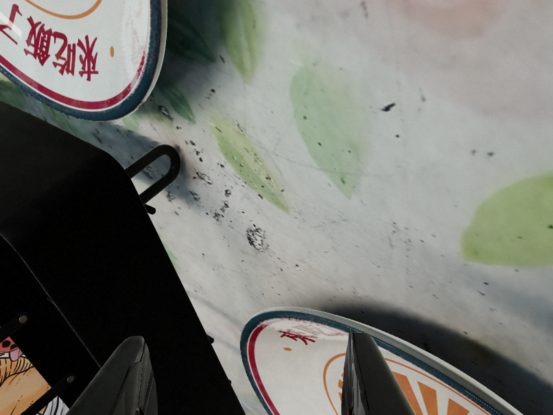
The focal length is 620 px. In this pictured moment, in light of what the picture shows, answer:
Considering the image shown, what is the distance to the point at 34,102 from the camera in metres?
0.344

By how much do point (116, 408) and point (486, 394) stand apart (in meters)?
0.119

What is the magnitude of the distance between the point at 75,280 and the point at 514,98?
0.176 metres

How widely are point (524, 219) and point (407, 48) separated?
53mm

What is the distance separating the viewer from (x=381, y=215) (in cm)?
19.5

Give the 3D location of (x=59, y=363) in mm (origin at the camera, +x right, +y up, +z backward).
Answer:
(-211, -151, -601)

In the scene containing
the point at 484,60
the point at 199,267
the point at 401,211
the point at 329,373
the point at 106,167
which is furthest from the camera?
the point at 199,267

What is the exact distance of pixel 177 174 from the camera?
26.5 centimetres

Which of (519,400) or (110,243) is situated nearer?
(519,400)

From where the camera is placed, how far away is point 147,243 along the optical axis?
263 mm

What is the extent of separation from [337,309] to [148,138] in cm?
11.1

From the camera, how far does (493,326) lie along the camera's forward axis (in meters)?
0.192

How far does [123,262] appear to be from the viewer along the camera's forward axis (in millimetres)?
256

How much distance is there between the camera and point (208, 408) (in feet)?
1.091

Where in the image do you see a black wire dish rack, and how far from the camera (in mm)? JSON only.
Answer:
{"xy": [25, 248], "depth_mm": 222}

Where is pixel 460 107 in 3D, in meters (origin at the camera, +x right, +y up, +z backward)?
(0.044, 0.024, -0.148)

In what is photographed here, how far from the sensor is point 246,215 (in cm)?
25.8

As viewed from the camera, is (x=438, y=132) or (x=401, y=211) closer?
(x=438, y=132)
